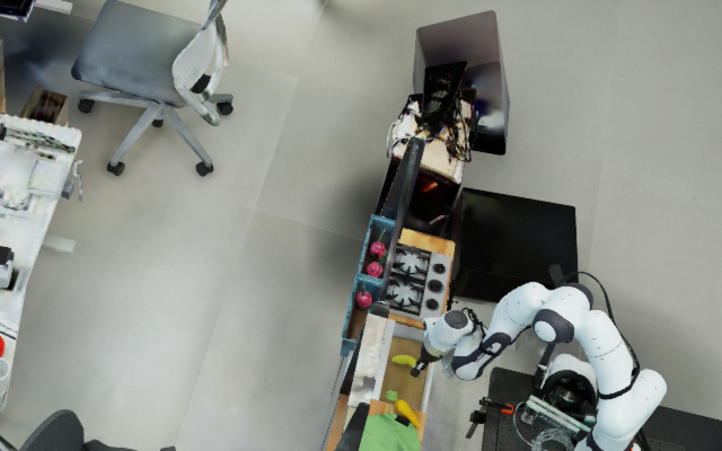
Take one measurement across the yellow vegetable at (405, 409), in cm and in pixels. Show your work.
Physical span ≈ 15.4 cm
Opposite edges: (387, 391), (419, 423)
Span in pixels = √((419 − 387)² + (423 − 391)²) = 45 px
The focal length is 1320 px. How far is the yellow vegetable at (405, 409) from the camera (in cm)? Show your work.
Distance from the camera = focal length × physical span / span in pixels = 1320 × 15.4 / 45 = 451.7 cm
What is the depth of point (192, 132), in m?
5.576
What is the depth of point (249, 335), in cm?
501.1
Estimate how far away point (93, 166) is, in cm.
536.9
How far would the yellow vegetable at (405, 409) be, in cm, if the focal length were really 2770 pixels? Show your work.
Distance from the camera = focal length × physical span / span in pixels = 2770 × 15.4 / 45 = 948.0 cm
